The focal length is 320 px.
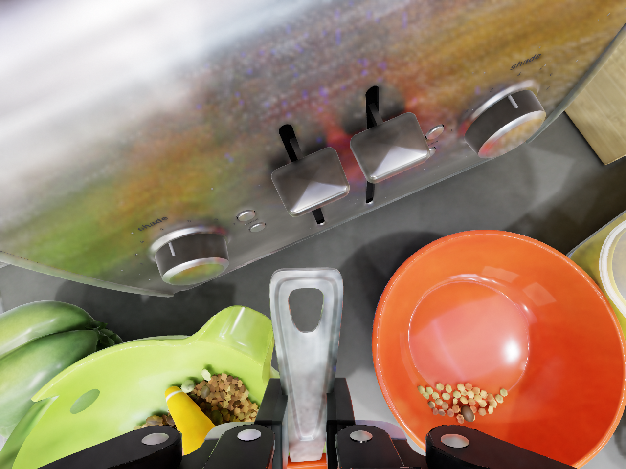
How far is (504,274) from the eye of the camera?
0.739 ft

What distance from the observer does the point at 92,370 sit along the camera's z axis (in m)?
0.192

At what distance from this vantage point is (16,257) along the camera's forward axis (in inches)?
4.81

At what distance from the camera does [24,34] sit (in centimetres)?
7.7

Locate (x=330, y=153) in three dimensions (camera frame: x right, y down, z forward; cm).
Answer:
(0.7, -3.2, 12.7)

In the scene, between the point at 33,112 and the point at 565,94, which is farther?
the point at 565,94

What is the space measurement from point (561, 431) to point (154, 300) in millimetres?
294

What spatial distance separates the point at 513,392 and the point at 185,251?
228 millimetres

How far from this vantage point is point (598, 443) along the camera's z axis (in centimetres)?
17.2

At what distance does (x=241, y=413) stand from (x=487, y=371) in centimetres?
17.4

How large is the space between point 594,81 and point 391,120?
0.663 ft

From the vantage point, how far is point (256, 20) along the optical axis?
3.37 inches

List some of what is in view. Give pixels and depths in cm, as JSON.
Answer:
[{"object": "seeds", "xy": [470, 416], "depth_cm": 21.0}, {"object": "bowl", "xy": [565, 322], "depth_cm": 20.9}]

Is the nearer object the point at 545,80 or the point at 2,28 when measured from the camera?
the point at 2,28

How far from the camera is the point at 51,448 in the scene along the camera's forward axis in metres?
0.196

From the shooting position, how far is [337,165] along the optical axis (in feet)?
0.415

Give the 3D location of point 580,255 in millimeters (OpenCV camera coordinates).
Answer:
(176, 14, 212)

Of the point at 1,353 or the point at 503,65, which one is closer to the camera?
the point at 503,65
